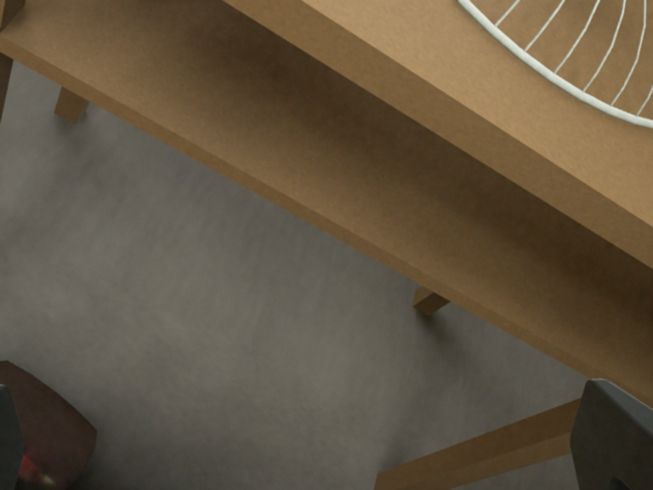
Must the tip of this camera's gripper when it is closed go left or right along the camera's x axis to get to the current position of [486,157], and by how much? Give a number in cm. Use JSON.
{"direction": "right", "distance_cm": 10.2}

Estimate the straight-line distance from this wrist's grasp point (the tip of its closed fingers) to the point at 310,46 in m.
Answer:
0.314

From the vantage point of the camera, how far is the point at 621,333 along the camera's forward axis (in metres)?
0.746

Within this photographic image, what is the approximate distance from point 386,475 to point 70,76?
2.725 ft

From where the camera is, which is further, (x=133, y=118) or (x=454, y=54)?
(x=133, y=118)

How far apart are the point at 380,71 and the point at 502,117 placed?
0.257ft

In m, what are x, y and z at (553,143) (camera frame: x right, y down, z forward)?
(0.137, -0.062, 0.427)

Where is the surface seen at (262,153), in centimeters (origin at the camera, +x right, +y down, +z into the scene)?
(-5.6, -8.0, 62.0)

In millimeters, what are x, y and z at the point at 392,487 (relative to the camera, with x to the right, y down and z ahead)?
(104, 382, 1112)

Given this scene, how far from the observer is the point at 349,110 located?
70.0 cm

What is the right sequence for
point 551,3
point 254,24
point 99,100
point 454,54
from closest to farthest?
point 454,54
point 551,3
point 99,100
point 254,24

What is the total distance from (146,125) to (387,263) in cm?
24.5

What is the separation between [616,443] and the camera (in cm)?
9.9

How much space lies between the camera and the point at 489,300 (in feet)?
2.208

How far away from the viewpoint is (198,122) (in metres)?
0.601

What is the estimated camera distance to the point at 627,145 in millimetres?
468

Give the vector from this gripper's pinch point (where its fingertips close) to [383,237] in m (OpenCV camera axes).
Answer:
(0.057, -0.033, 0.531)

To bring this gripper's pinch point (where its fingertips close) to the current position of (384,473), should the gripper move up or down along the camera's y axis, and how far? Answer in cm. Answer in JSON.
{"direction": "down", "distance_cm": 34.7}

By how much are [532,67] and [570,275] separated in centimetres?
35.6

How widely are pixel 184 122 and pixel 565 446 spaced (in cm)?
59.0

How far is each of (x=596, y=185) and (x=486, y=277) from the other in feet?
0.872

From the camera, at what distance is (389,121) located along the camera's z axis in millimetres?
721

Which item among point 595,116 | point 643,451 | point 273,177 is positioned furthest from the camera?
point 273,177

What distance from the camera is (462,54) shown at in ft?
1.389

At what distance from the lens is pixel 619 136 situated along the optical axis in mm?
468

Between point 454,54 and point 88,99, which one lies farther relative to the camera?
point 88,99

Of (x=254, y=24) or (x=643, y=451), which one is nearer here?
(x=643, y=451)
